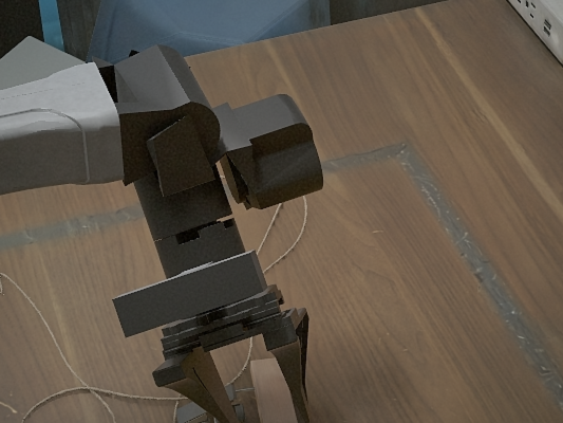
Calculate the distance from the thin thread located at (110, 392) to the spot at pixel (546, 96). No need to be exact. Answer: 0.5 meters
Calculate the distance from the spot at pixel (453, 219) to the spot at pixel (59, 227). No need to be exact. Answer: 0.4 meters
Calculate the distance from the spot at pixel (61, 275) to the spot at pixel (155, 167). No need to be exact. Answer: 0.4 meters
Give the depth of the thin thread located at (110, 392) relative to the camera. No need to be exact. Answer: 1.1 meters
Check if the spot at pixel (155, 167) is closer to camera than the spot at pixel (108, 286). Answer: Yes
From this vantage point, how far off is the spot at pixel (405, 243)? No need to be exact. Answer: 1.2 meters
